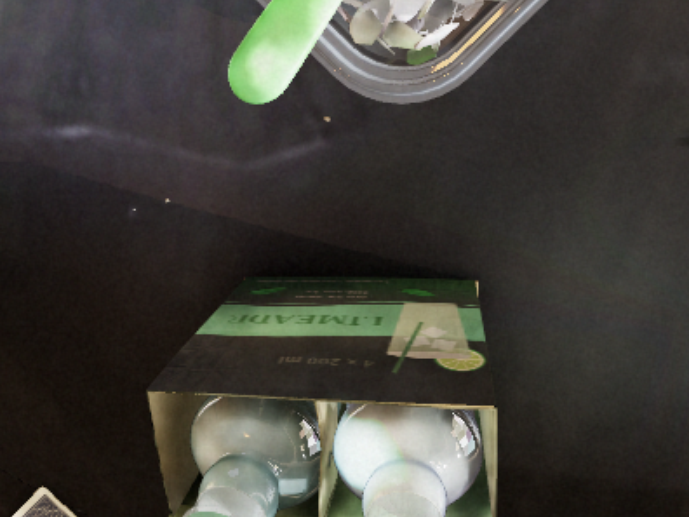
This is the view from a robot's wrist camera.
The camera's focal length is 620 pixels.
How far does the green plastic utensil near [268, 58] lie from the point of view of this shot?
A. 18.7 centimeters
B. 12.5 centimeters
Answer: A
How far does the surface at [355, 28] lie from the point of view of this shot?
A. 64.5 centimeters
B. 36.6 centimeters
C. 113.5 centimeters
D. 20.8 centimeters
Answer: D
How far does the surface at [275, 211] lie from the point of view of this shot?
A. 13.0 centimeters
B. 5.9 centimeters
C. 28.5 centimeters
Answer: C
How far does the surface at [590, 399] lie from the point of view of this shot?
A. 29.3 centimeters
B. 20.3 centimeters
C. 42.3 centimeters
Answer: A
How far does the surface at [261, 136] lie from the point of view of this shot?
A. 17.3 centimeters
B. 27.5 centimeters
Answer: B
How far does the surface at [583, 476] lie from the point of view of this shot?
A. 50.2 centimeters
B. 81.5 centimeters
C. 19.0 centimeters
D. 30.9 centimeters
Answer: D
